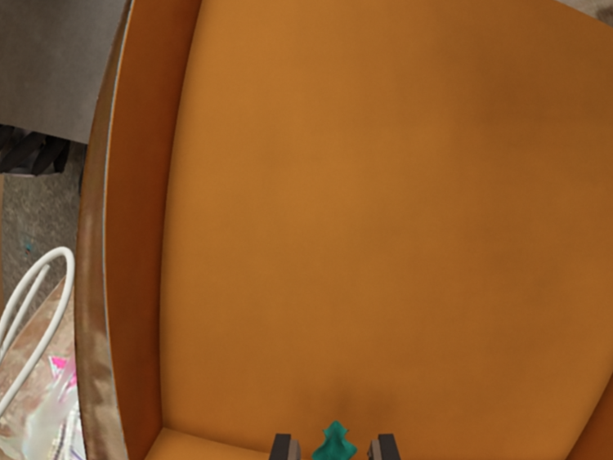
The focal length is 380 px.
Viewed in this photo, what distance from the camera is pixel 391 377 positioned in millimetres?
124

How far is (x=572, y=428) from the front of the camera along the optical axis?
126 mm

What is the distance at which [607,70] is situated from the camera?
95mm

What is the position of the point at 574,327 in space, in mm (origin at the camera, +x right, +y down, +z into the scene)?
(100, 38, 116)

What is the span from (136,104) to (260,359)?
0.09 metres

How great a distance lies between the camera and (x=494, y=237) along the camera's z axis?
111mm

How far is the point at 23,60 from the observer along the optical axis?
0.29 meters

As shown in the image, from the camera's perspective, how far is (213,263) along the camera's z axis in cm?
12.0

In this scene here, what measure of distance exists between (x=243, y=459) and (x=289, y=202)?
0.10 metres

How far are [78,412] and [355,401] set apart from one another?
0.29m

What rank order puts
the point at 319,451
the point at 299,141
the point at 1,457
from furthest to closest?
the point at 1,457 → the point at 299,141 → the point at 319,451

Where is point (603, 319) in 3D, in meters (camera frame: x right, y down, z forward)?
(0.115, 0.036, 0.114)

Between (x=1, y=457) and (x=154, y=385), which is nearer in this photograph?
(x=154, y=385)

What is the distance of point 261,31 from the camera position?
104 millimetres

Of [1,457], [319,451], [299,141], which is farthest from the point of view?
[1,457]

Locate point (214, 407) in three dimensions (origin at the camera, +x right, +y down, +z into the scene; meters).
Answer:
(-0.036, 0.068, 0.133)

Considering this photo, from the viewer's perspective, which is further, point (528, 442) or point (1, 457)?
point (1, 457)

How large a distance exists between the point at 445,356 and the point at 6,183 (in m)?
0.88

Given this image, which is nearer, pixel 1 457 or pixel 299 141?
pixel 299 141

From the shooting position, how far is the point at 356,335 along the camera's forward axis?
0.400 feet

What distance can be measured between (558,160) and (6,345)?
1.083ft

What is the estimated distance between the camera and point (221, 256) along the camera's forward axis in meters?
0.12

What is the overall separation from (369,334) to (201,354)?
0.195 feet
